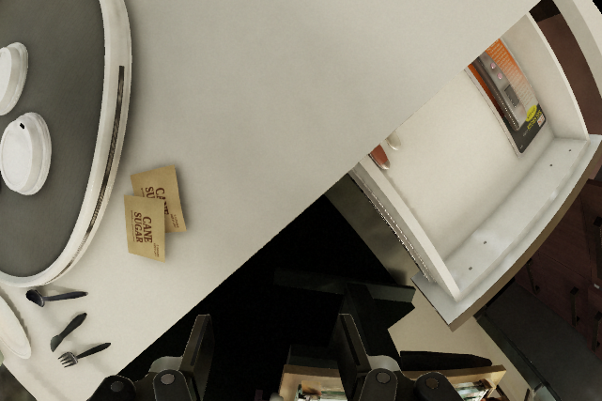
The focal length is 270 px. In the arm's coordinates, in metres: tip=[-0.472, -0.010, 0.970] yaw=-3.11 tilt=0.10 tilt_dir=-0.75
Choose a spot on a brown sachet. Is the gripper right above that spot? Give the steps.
Brown sachet: pixel (147, 181)
Where the gripper would land: (289, 173)
Offset right in the image ~ -0.122 m
Offset up in the image ~ 0.061 m (measured in the arm's xy plane; from this camera angle, the point appears below the landing spot)
Image right, in the arm's axes = (cos(yaw), sin(yaw)) = (cos(-3.11), sin(-3.11)) = (-1.000, -0.032)
Image up, in the arm's axes = (-sin(yaw), cos(yaw)) = (0.032, -1.000)
Move = offset right * image right + offset up * image up = -0.122 * (-1.000, -0.032) + 0.061 * (0.032, -1.000) = (0.124, -0.057) m
Goal = tip + move = (-0.472, -0.010) + (0.124, -0.057) = (-0.348, -0.067) m
Length of the move = sqrt(0.124**2 + (-0.057)**2) = 0.136 m
Lined up (within 0.02 m)? 0.136 >= 0.02, so no
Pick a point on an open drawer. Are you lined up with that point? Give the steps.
Open drawer: pixel (451, 204)
Where the gripper would land: (289, 173)
Offset right in the image ~ 0.262 m
Offset up in the image ~ 0.021 m (measured in the arm's xy plane; from this camera angle, the point appears below the landing spot)
Image right, in the arm's axes = (cos(yaw), sin(yaw)) = (cos(-3.11), sin(-3.11)) = (-1.000, -0.032)
Image up, in the arm's axes = (-sin(yaw), cos(yaw)) = (0.032, -1.000)
Move = offset right * image right + offset up * image up = 0.262 * (-1.000, -0.032) + 0.021 * (0.032, -1.000) = (-0.261, -0.029) m
Goal = tip + move = (-0.472, -0.010) + (-0.261, -0.029) = (-0.733, -0.039) m
Length of the move = sqrt((-0.261)**2 + (-0.029)**2) = 0.263 m
Lined up (within 0.02 m)? 0.263 >= 0.02, so no
